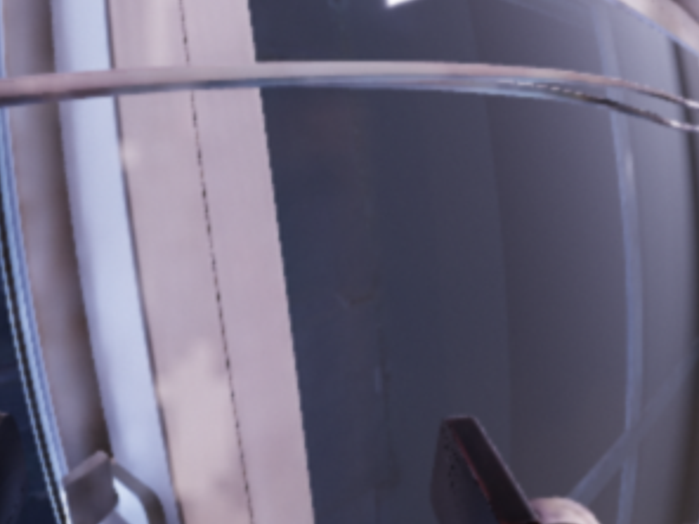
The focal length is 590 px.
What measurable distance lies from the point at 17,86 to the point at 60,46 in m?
0.102

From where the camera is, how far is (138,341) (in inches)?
3.97

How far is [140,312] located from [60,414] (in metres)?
0.042

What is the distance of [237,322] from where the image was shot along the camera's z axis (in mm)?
112

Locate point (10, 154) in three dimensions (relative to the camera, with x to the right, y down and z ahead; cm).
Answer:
(-7.2, -2.3, 11.0)

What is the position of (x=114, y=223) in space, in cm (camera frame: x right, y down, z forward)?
(-4.2, -0.7, 10.0)

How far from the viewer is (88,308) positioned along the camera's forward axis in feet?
0.387

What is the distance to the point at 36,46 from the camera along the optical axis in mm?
112

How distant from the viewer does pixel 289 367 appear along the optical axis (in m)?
0.121

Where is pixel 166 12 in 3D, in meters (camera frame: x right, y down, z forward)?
(-0.033, -0.047, 0.100)

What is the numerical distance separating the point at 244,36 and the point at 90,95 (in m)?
0.091

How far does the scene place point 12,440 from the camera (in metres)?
0.102

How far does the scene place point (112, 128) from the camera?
0.313 feet

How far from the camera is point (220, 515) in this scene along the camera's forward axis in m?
0.109

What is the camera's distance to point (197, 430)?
0.345 ft
